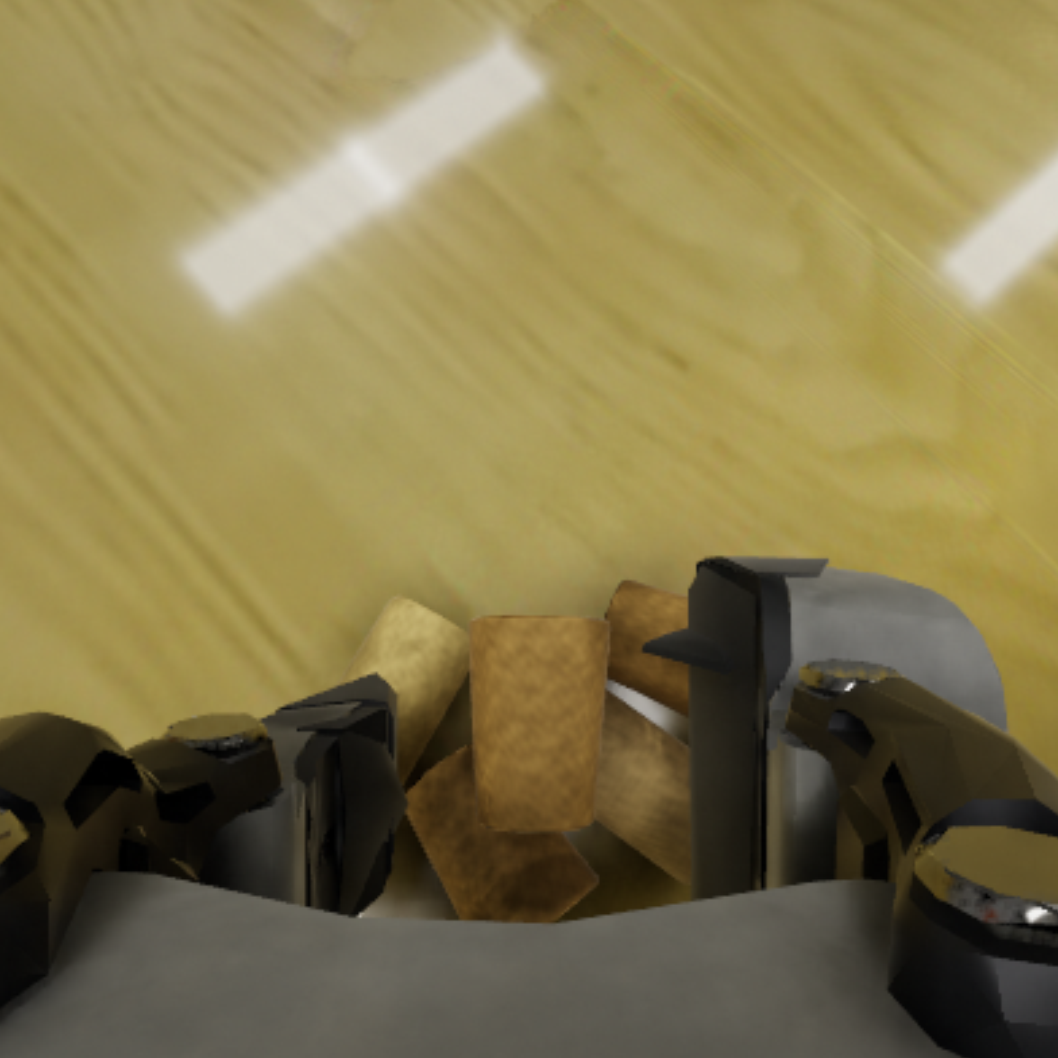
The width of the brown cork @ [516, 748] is 19mm.
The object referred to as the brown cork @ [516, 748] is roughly 30mm long.
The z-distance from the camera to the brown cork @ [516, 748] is 121mm.
